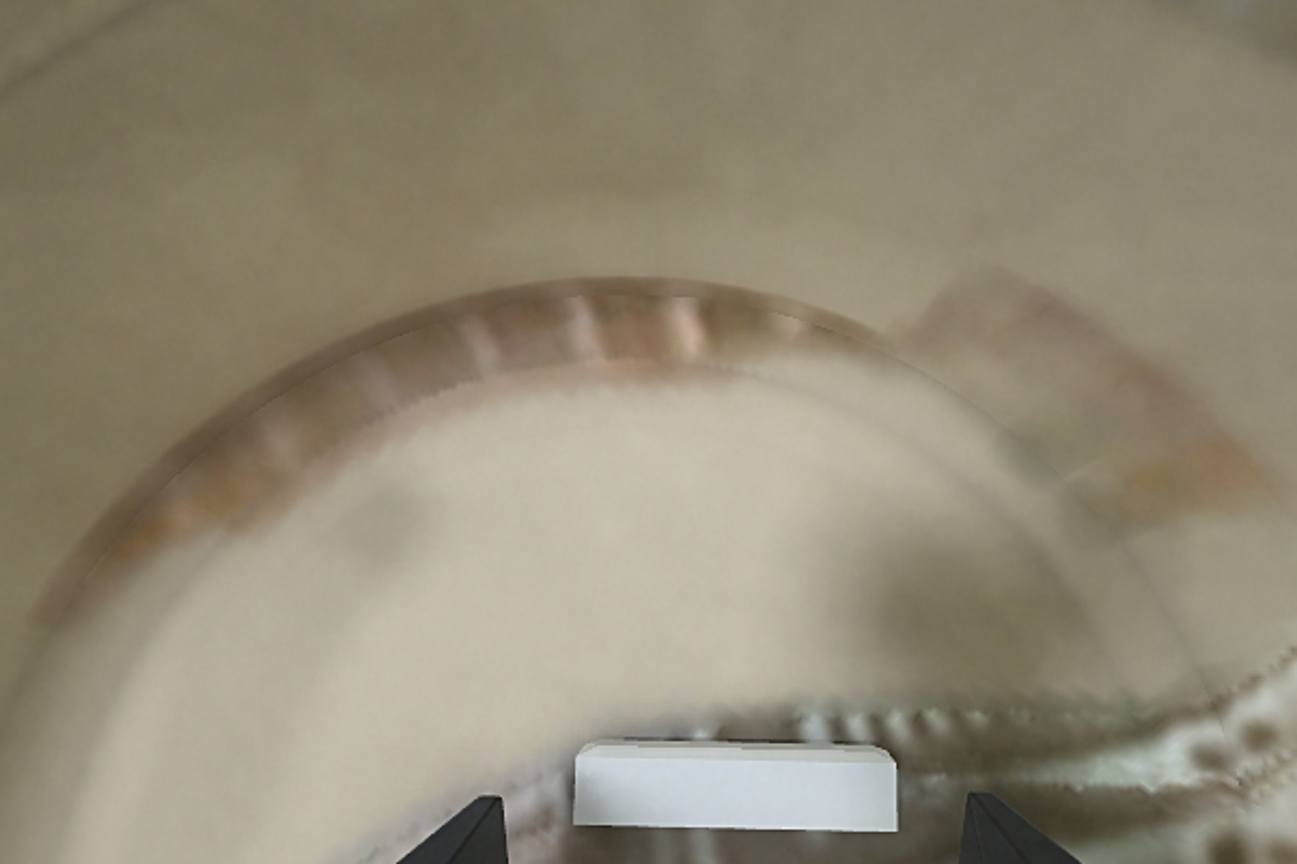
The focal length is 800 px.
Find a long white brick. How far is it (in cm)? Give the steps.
Pixel: (759, 778)
Opposite edges: (575, 781), (896, 788)
Span in pixels = √((896 - 575)² + (788 - 781)²) = 321 px
Physical span ≈ 4.9 cm
Distance from the camera = focal length · physical span / span in pixels = 800 · 4.9 / 321 = 12.2 cm
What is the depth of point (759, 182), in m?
0.102
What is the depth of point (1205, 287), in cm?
8.2
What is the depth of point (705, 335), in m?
0.134
